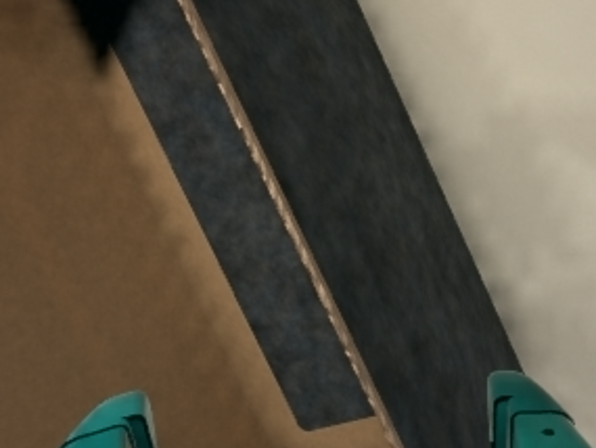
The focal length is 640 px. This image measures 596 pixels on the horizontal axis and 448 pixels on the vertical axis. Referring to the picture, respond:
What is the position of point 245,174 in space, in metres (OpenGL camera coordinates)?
(-0.018, 0.018, -0.243)

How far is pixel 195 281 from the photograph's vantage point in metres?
0.270

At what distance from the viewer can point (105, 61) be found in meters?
0.259

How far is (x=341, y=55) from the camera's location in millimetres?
174

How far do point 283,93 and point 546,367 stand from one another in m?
0.136

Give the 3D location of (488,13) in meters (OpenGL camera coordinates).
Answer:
(0.058, 0.064, -0.183)

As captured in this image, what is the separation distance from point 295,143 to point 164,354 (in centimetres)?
14.3

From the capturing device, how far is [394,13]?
199mm

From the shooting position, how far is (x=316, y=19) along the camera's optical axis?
168 mm

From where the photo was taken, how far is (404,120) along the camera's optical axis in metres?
0.198

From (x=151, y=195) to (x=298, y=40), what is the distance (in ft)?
0.424

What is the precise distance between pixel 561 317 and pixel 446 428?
0.075m

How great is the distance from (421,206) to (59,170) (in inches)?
5.30

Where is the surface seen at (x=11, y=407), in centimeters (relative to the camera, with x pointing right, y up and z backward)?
(-8.2, -5.3, -21.6)

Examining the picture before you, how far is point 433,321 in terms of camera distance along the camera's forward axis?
164mm

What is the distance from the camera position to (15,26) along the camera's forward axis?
0.251 m

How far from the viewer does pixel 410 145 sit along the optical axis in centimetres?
19.5
